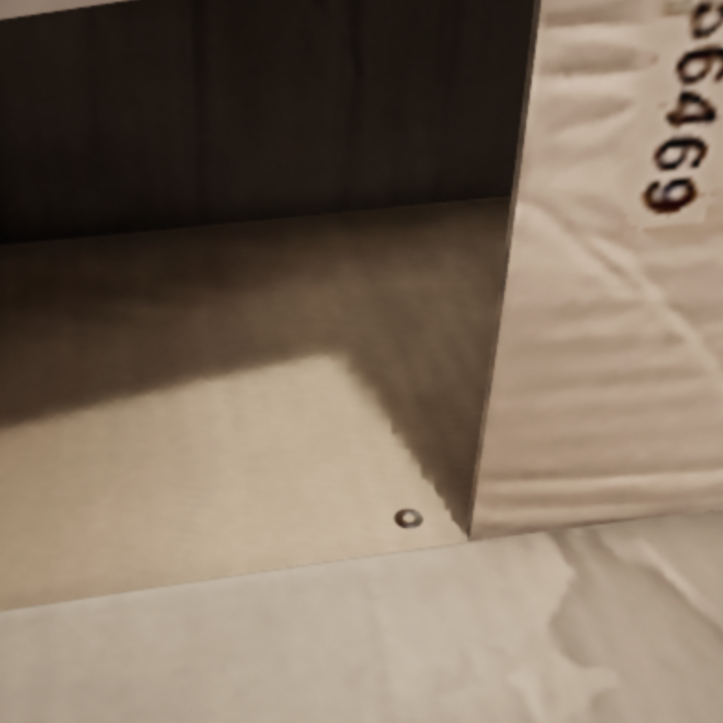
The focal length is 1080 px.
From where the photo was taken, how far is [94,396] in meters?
0.271

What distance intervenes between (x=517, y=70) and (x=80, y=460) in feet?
0.601

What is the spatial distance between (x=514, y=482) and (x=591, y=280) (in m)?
0.049

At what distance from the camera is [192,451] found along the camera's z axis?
0.837 feet

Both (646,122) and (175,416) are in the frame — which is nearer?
(646,122)

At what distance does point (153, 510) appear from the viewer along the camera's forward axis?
23.8 cm

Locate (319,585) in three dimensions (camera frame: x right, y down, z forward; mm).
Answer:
(-9, 45, 216)

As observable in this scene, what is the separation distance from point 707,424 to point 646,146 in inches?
2.68

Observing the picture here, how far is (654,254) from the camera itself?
0.196 metres

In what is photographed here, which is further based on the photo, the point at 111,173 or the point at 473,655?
the point at 111,173

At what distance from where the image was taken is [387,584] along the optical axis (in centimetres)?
21.7

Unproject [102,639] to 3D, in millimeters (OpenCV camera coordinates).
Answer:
(-49, 53, 200)

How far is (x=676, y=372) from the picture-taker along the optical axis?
214 millimetres

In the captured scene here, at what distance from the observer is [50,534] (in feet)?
0.757

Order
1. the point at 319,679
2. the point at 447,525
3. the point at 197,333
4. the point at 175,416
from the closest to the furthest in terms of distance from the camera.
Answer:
the point at 319,679
the point at 447,525
the point at 175,416
the point at 197,333

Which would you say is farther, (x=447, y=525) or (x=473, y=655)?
(x=447, y=525)

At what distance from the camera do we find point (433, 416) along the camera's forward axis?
26.8 centimetres

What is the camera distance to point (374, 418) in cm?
26.7

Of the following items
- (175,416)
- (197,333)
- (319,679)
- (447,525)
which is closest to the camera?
(319,679)

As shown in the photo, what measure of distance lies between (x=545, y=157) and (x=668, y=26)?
0.027 m

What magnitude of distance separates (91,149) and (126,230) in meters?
0.029

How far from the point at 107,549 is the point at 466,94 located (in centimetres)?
18.7

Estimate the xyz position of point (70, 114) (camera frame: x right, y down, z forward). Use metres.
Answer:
(-0.085, -0.072, 0.314)
